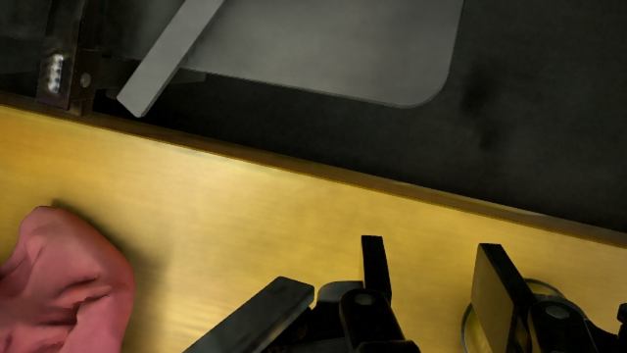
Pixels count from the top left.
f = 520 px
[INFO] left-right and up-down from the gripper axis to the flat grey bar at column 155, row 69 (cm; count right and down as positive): -12.8, -5.1
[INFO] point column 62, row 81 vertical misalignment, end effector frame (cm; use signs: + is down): -4.8
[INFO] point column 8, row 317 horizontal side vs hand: left
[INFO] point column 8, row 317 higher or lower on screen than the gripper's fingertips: lower
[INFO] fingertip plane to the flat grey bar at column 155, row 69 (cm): 11.3
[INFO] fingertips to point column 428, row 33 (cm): 14.1
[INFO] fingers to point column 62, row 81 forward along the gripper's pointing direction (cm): 7.6
